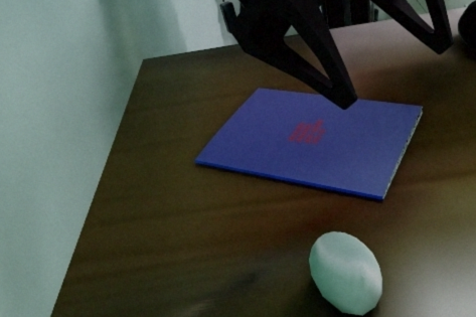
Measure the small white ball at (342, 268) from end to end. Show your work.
Real size ~ 6.2 cm
Edges: (315, 241), (377, 303)
Apparent size = sqrt((377 - 315)**2 + (303 - 241)**2) = 88 px
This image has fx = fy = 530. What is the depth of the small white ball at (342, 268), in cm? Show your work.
Distance = focal length * real size / apparent size = 530 * 6.2 / 88 = 37.3 cm
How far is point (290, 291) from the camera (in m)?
0.416
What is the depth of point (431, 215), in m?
0.463
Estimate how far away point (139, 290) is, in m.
0.438
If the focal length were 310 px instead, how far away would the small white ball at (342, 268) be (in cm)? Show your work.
Distance = focal length * real size / apparent size = 310 * 6.2 / 88 = 21.8 cm
